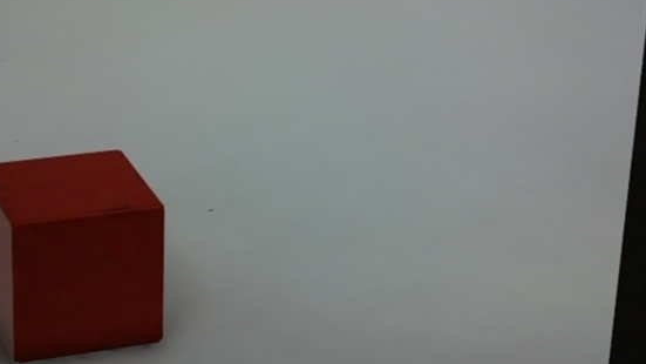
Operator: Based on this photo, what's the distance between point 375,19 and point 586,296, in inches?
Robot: Around 11.8 in.
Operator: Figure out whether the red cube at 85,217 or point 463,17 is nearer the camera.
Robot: the red cube at 85,217
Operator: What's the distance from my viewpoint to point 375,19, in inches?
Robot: Somewhere near 38.5 in.
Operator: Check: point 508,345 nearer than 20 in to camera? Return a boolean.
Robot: False
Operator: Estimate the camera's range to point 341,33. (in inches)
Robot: Point 341,33 sits about 37.6 in away.
